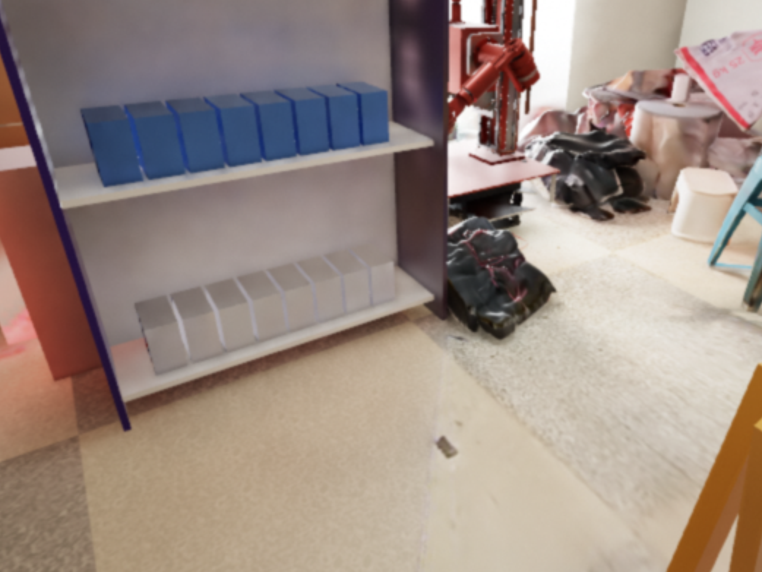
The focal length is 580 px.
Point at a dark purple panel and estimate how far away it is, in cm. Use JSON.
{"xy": [408, 6], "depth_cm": 152.2}
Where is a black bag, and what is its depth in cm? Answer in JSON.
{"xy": [468, 280], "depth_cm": 181.2}
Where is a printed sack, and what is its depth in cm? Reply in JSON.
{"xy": [743, 78], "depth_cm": 252.3}
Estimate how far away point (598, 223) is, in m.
2.52
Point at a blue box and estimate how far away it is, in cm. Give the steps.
Pixel: (174, 142)
Edges: (90, 147), (388, 118)
Size in the image = √((388 - 90)² + (147 - 118)²) = 299 px
True size ≈ 66.8 cm
Distance = focal length · true size / size in the image = 580 · 66.8 / 299 = 129.6 cm
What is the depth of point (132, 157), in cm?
121.3
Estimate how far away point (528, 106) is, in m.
3.66
